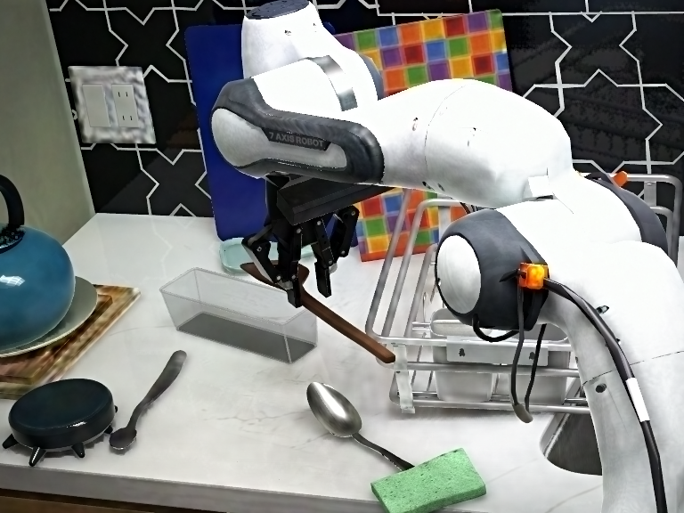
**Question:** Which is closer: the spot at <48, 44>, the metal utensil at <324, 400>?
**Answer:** metal utensil at <324, 400>

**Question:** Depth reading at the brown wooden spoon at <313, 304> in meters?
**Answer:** 2.25

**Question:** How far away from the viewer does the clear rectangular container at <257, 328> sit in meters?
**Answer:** 2.48

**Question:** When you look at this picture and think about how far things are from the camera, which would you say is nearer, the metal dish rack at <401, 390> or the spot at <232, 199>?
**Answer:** metal dish rack at <401, 390>

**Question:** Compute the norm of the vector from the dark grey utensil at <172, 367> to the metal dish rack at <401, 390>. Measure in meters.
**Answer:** 0.35

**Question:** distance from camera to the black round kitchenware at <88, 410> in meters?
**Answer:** 2.41

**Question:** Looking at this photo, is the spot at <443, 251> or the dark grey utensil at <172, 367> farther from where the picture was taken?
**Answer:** dark grey utensil at <172, 367>

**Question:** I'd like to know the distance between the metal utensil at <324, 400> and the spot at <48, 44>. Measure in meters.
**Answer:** 0.81

